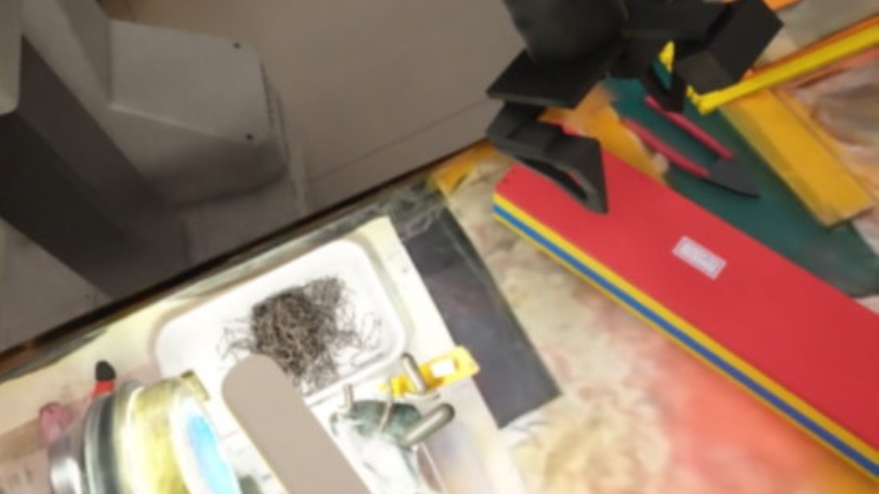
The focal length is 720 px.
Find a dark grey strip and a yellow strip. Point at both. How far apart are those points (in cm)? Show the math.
Dark grey strip: pixel (489, 334), depth ≈ 53.0 cm
Yellow strip: pixel (806, 177), depth ≈ 54.3 cm
Gap in the image plane ≈ 27.0 cm
Depth gap = 54.3 - 53.0 = 1.3 cm
Total distance = sqrt(gap in the image plane^2 + depth gap^2) = sqrt(27.0^2 + 1.3^2) = 27.0 cm
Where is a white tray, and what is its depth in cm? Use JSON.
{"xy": [198, 337], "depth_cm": 55.7}
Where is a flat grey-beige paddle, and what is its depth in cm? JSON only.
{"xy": [301, 472], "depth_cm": 28.6}
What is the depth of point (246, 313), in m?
0.561
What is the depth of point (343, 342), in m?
0.540
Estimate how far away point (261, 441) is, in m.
0.286
